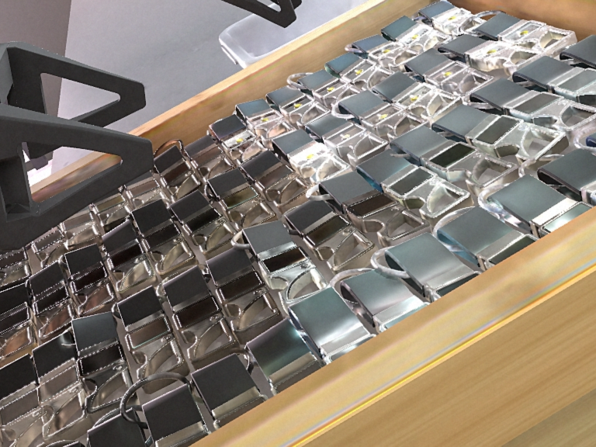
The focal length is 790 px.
The estimated depth of pixel column 279, row 186 from the camera is 44.5 cm.
The camera sees pixel column 293, row 202 at a depth of 42.6 cm.
Out of pixel column 43, row 265 and pixel column 233, row 317, closest to the camera is pixel column 233, row 317.
